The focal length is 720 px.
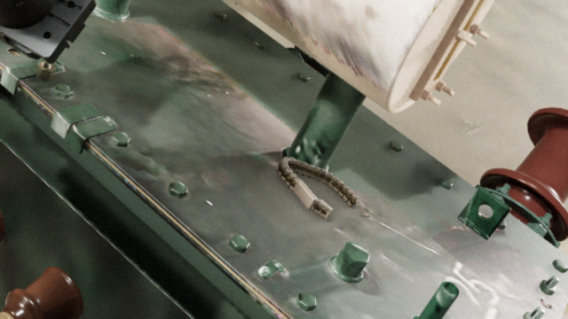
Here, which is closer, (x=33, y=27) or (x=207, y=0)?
(x=33, y=27)

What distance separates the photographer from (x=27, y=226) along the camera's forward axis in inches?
26.78

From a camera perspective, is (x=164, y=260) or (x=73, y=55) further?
(x=73, y=55)

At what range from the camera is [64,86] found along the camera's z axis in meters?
0.677

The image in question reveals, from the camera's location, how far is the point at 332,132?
2.365 feet

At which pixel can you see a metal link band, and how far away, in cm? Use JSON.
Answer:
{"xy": [291, 183], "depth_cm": 70.6}

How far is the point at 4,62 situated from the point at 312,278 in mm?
352

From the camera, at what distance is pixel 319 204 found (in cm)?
68.8

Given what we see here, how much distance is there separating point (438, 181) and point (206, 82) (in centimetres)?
29.8

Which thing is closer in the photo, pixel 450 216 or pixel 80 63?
pixel 80 63

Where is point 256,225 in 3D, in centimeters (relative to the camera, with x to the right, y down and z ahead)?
(-2.4, 5.9, 64.4)

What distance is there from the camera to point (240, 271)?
587 millimetres

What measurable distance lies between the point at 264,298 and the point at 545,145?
56.1cm

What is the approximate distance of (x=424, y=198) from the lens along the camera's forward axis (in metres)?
0.813

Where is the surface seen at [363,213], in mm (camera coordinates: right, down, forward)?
(81, 56, 733)

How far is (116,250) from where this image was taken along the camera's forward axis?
61.5 cm

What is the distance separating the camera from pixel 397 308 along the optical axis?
63.5 centimetres

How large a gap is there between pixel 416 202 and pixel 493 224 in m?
0.087
